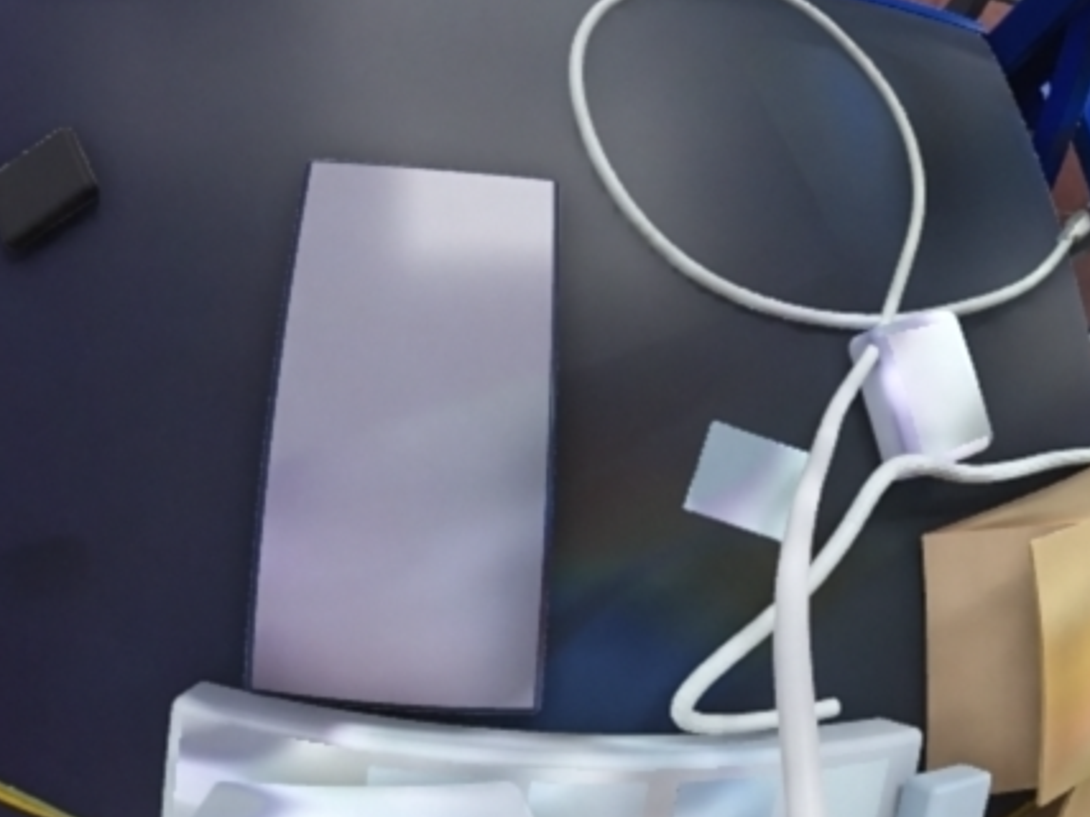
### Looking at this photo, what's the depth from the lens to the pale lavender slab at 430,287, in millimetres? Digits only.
204

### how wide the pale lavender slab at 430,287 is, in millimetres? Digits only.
83

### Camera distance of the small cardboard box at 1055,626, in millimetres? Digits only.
136

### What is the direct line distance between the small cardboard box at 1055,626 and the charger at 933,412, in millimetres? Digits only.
87

